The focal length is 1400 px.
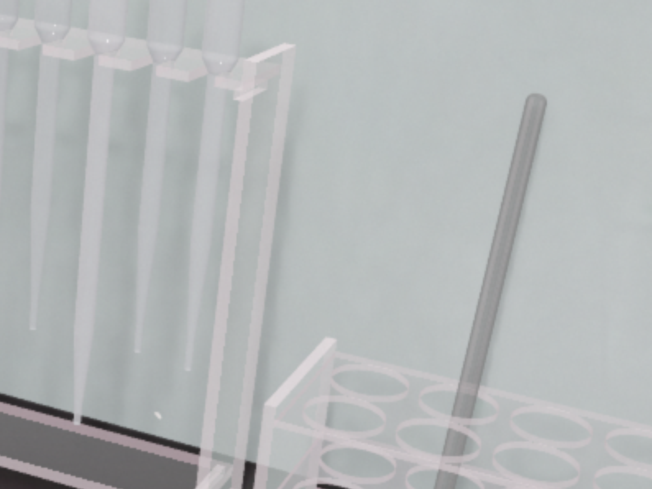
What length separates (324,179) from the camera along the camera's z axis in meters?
0.576

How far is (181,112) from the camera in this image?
0.588 meters

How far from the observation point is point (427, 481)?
59.8 centimetres

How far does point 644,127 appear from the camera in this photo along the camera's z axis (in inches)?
20.95

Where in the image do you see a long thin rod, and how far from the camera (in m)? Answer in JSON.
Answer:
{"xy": [473, 348], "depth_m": 0.539}

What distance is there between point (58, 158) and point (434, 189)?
0.552 ft

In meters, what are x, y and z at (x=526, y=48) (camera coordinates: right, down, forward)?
(0.076, -0.074, 0.538)

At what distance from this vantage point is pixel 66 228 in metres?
0.619

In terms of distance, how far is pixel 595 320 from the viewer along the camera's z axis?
21.94 inches

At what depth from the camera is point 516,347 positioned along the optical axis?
0.570 meters

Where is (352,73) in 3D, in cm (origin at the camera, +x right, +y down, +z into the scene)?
(1.0, -6.8, 56.1)

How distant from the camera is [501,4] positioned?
536 millimetres

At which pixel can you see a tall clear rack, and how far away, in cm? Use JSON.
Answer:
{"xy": [2, 438], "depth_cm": 58.1}
